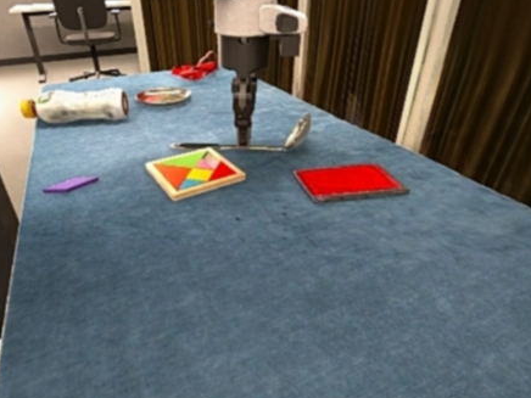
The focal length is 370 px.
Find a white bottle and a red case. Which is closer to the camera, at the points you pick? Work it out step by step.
White bottle: pixel (95, 108), depth ≈ 75.7 cm
Red case: pixel (324, 178), depth ≈ 52.2 cm
Compare the depths: 52.2 < 75.7
Closer to the camera: red case
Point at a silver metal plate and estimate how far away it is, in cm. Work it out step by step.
Pixel: (160, 99)
Edge pixels: (135, 97), (188, 97)
Apparent size = 188 - 135 = 53 px
True size ≈ 13.0 cm
Depth = focal length · true size / apparent size = 370 · 13.0 / 53 = 90.8 cm
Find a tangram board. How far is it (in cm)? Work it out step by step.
Pixel: (211, 156)
Edge pixels: (157, 182), (231, 164)
Apparent size = √((231 - 157)² + (182 - 164)²) = 76 px
True size ≈ 11.7 cm
Depth = focal length · true size / apparent size = 370 · 11.7 / 76 = 57.0 cm
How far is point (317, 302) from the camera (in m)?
0.339
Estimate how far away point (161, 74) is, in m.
1.136
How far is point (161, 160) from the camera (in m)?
0.590
